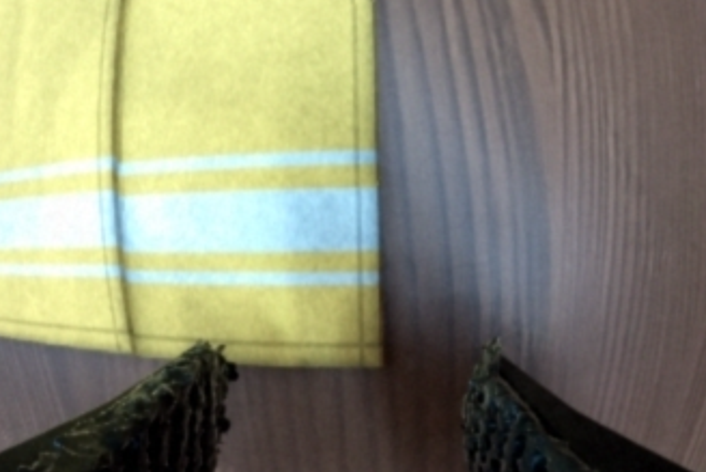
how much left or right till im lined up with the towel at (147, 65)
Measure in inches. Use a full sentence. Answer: The sideways correction needed to align the end effector with the towel is 2.9 in left.
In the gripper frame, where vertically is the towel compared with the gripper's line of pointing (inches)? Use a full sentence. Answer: In the wrist camera image, the vertical offset of the towel from the gripper's pointing line is 2.7 in up.
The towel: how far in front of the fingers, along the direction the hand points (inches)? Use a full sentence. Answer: Projected onto the approach axis, the distance from the fingertips to the towel comes to 2.6 in.
